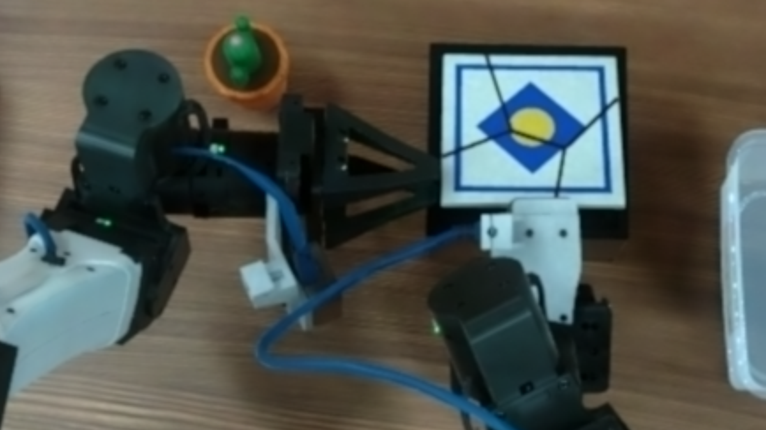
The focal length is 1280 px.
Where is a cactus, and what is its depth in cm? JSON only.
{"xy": [262, 64], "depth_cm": 92.1}
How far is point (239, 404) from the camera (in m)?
0.93
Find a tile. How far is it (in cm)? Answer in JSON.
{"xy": [572, 138], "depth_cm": 86.2}
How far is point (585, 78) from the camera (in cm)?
88.7
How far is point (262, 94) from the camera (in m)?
0.92
